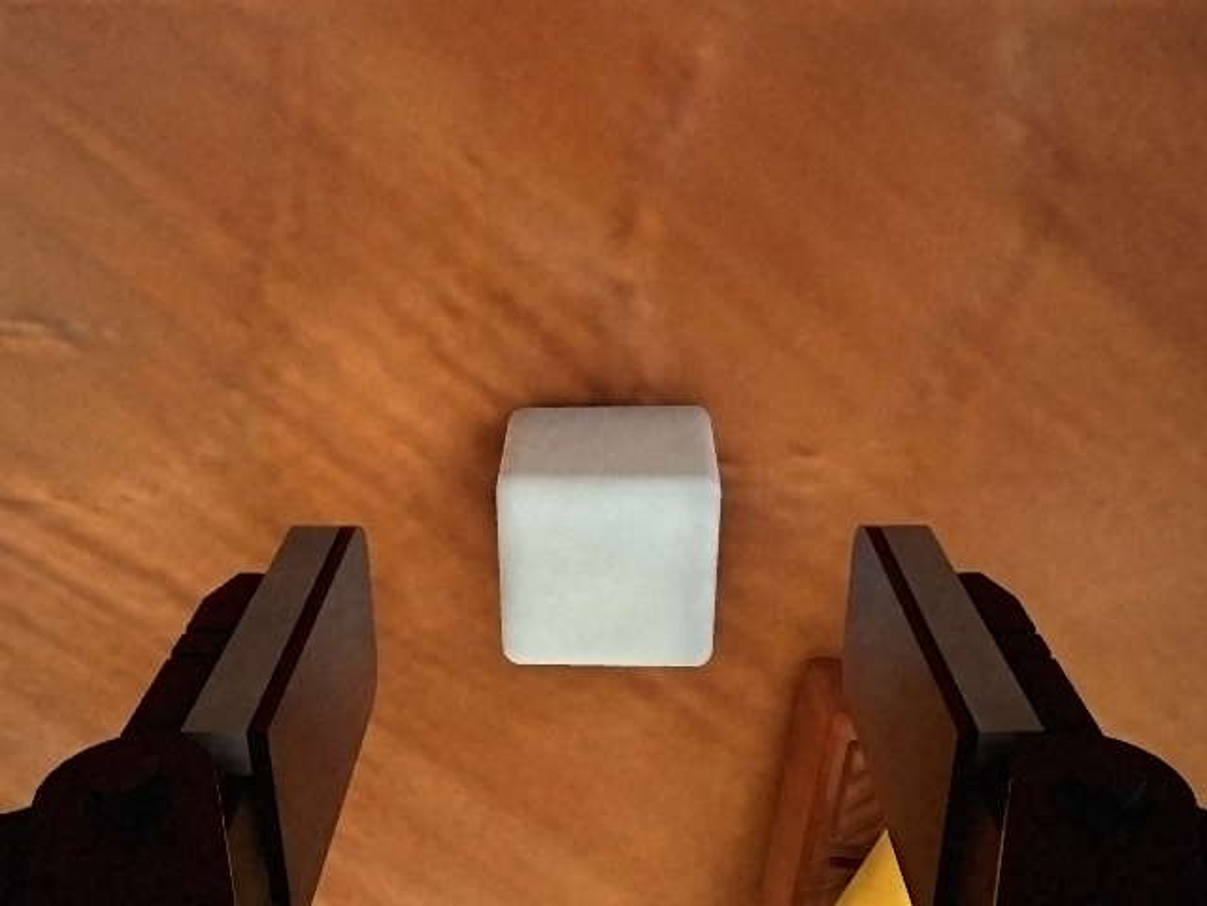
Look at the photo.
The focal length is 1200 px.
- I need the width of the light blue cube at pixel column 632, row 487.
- About 2.4cm.
